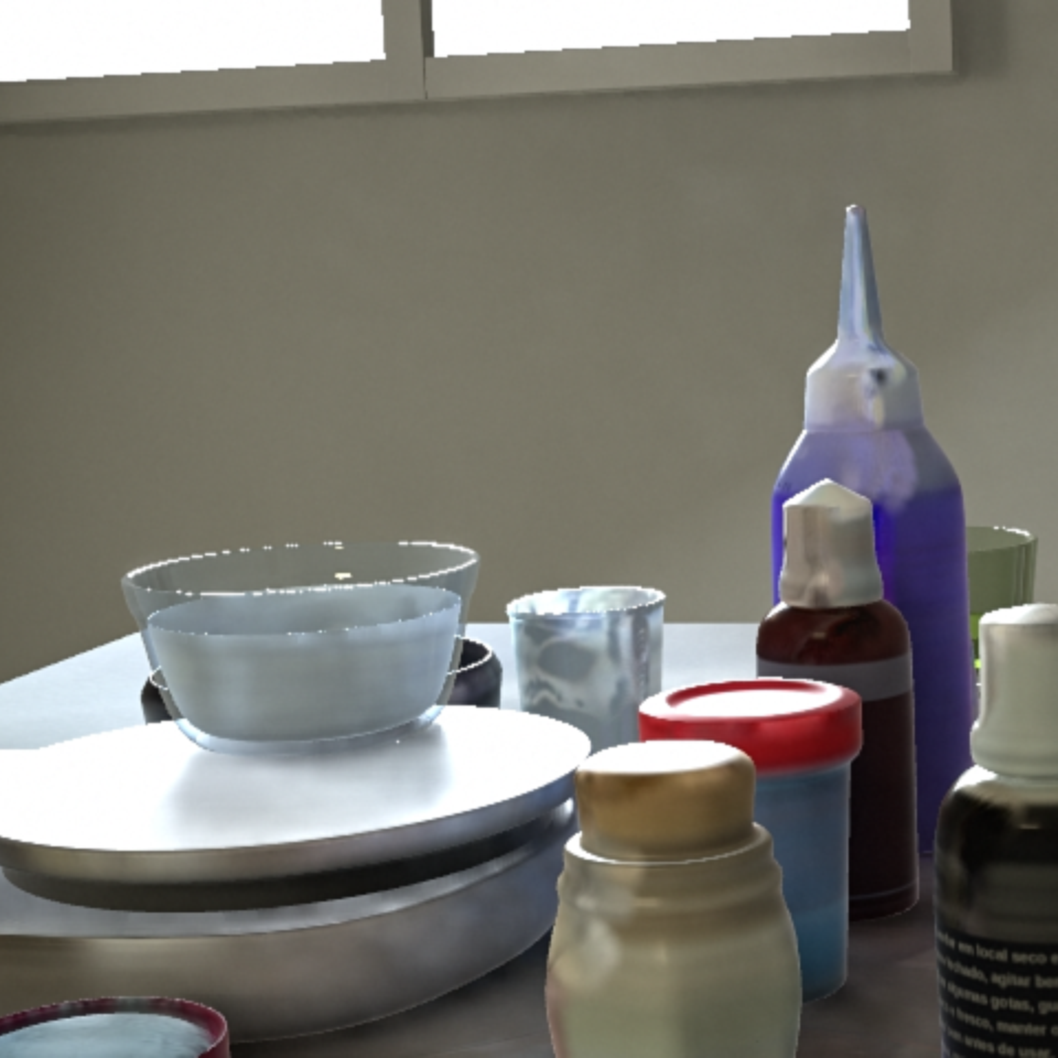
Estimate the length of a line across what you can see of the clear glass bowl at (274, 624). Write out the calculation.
Physical size ≈ 7.1 cm
Edge pixels: (148, 659), (462, 640)
Apparent size = sqrt((462 - 148)^2 + (659 - 640)^2) = 315 px
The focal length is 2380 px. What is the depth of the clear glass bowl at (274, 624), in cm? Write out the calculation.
Depth = focal length * physical size / apparent size = 2380 * 7.1 / 315 = 53.6 cm
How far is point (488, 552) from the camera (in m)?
2.326
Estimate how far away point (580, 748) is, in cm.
53.2
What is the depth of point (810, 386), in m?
0.576
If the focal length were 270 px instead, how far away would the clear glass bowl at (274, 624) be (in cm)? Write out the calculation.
Depth = focal length * physical size / apparent size = 270 * 7.1 / 315 = 6.1 cm
